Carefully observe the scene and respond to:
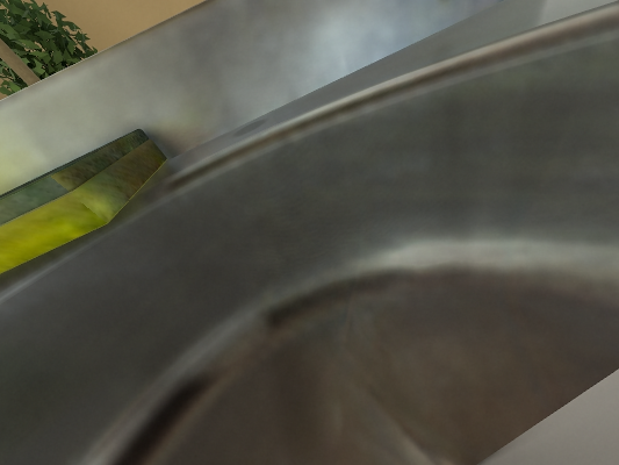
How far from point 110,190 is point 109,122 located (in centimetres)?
6.7

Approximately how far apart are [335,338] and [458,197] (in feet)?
0.319

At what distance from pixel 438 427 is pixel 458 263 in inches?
2.96

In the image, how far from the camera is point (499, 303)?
105 mm

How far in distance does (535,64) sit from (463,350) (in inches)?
4.40

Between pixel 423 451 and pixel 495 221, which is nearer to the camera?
pixel 423 451

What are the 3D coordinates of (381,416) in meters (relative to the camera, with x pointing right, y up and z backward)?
(0.032, -0.080, -0.095)

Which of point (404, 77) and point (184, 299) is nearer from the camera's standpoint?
point (404, 77)

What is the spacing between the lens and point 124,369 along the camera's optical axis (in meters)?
0.111

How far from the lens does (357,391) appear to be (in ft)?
0.342

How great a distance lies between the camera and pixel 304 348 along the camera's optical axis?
0.125 meters

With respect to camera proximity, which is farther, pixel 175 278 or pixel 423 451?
pixel 175 278

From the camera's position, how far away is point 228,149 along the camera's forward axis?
10.0 centimetres

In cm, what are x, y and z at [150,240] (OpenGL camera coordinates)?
(-7.1, -0.3, -10.1)

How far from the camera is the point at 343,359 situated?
11.5 centimetres

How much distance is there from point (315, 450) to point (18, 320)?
12.8 cm

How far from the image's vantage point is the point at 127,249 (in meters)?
0.098

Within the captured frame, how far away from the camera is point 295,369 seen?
0.393 ft

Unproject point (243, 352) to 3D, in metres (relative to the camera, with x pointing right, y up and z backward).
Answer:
(-0.039, -0.072, -0.133)

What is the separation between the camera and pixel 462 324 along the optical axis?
0.346 feet

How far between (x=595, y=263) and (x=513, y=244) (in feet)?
0.092
